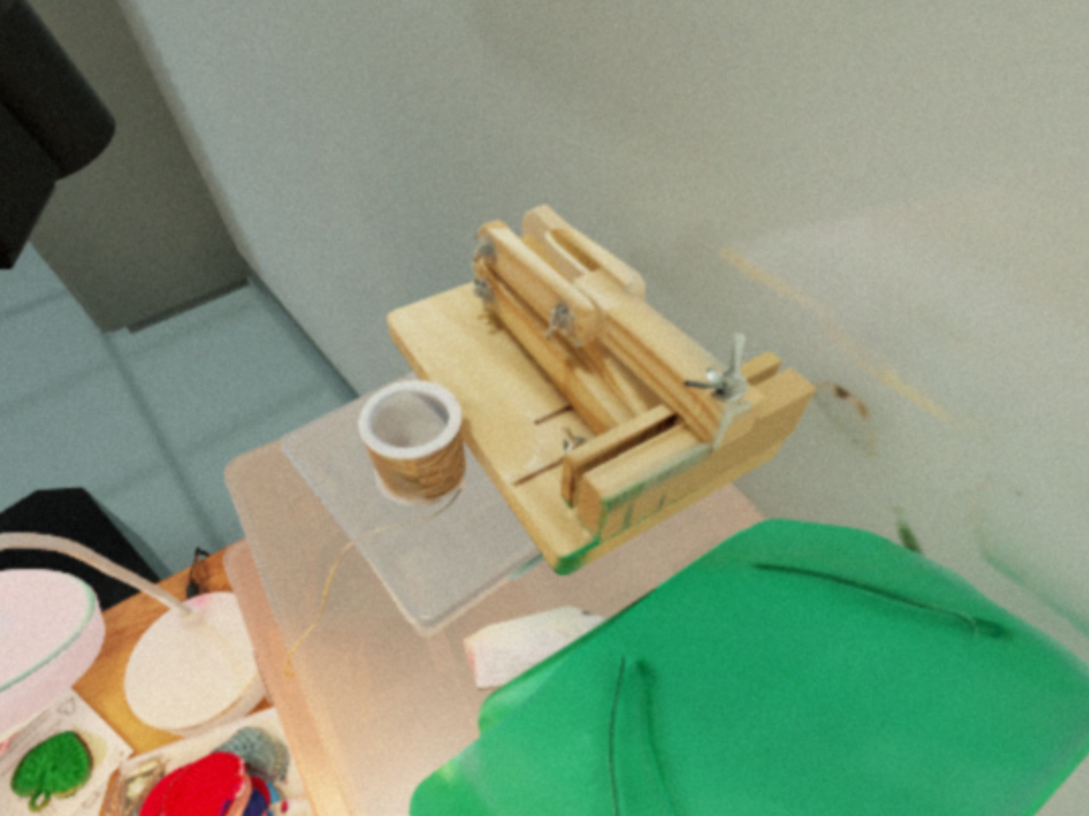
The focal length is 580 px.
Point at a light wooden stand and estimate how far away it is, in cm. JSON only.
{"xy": [588, 470], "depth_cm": 24.2}
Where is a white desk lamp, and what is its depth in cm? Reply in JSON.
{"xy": [21, 642], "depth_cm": 17.2}
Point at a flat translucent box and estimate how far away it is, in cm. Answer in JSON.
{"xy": [417, 563], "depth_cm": 28.2}
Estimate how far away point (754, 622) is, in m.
0.248
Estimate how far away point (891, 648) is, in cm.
24.8
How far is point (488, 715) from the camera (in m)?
0.270
